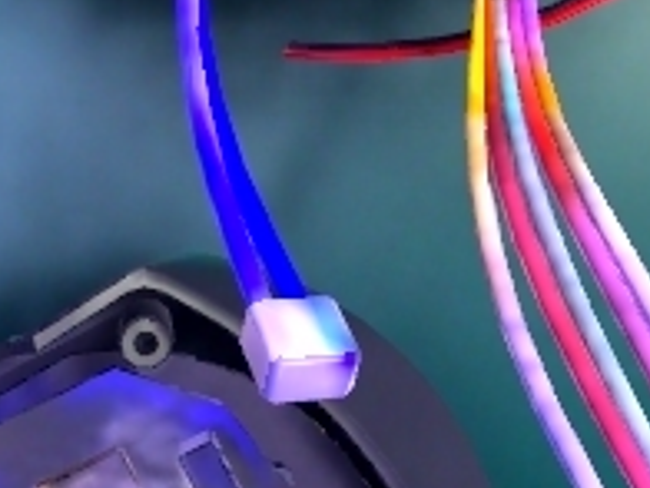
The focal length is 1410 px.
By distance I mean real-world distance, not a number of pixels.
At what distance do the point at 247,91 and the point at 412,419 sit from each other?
0.04 m

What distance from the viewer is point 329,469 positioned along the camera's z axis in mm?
160

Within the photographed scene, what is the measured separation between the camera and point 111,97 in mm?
166

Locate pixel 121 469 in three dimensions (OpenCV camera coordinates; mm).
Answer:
(-21, 23, 141)

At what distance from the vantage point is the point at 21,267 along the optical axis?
16.9 cm

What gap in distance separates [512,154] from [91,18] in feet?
0.26

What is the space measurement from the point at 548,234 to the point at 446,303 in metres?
0.08

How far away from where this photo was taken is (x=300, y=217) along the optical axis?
17.2 centimetres

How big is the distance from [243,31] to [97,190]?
0.084 feet

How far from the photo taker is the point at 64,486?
14.1 centimetres

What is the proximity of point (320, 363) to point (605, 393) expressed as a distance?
0.02 m

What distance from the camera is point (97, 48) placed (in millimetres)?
165

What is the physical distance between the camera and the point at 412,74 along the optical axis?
0.17 m

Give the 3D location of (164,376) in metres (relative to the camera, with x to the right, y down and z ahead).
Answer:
(-0.018, 0.015, 0.155)

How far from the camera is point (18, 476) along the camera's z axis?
0.466 ft

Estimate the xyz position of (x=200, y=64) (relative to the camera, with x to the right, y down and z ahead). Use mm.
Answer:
(-8, -11, 87)

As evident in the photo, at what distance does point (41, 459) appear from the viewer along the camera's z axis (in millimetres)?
142
